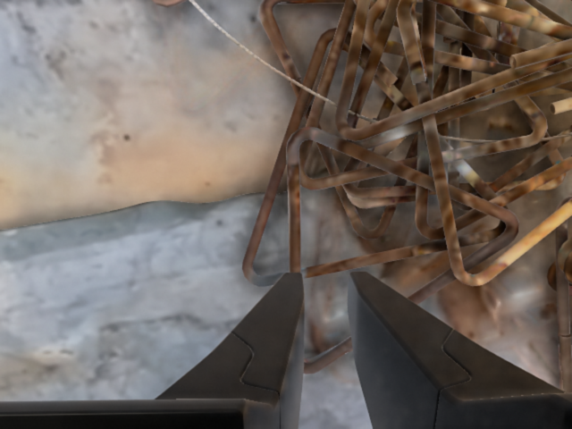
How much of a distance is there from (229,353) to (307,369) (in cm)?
17.1

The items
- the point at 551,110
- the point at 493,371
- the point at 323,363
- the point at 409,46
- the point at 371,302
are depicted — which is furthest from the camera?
the point at 323,363

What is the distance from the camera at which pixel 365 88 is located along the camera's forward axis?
0.20m

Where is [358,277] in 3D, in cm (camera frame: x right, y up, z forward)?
(1.6, -1.4, 10.4)

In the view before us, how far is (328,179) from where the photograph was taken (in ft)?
0.68

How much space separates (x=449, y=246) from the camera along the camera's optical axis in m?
0.20

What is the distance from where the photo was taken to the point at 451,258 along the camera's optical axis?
20.4 cm

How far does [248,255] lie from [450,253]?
0.09 metres

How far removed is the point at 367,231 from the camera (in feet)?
0.75

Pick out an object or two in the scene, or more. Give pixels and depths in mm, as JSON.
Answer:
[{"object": "rusty stirrup", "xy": [250, 251], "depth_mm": 226}]

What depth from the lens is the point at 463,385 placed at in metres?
0.06

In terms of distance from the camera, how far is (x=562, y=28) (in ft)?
0.57

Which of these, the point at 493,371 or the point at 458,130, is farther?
the point at 458,130

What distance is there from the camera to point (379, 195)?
0.22 metres

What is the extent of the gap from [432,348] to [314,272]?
0.15 meters

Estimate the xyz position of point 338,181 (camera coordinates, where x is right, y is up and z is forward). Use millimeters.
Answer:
(23, 14, 206)

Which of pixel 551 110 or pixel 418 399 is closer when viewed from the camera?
pixel 418 399

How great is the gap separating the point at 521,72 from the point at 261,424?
0.566 ft
